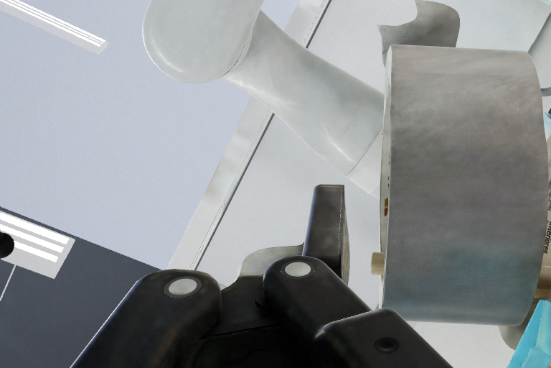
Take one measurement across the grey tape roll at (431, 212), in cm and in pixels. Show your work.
Real span: about 9.5 cm
Edge pixels: (462, 47), (464, 324)
Span in the image = sqrt((464 - 462)^2 + (324 - 47)^2) = 277 px
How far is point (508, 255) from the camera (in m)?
0.220
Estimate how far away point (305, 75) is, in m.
0.699
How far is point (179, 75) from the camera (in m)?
0.645
